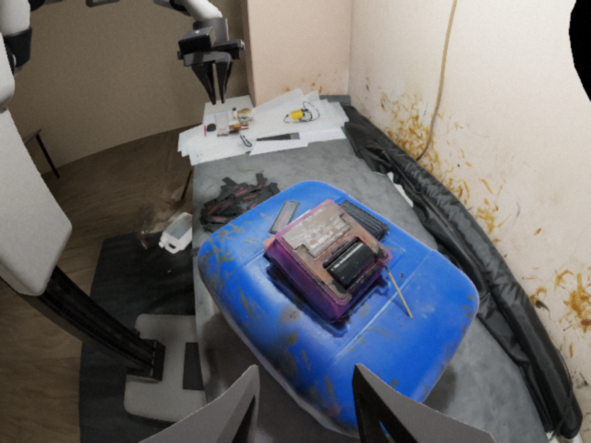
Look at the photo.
1. Where along the depth axis is the white plastic jug at (x=179, y=230), counting from the camera, in cm? Roughly is fine.
146 cm
2. Where along the depth axis is the white paper sheets at (x=197, y=140), counting from the camera, in cm? Roughly is fine.
96 cm
3. Where along the depth axis is the purple box at (x=318, y=264), counting from the camera, in cm? Roughly is fine.
23 cm
4. Where along the depth axis is the spot at (x=516, y=37), counting from the camera, in cm? Roughly is fine.
29 cm
5. Where along the depth axis is the spot at (x=307, y=34), counting from the camera, in cm? Roughly is fine.
91 cm
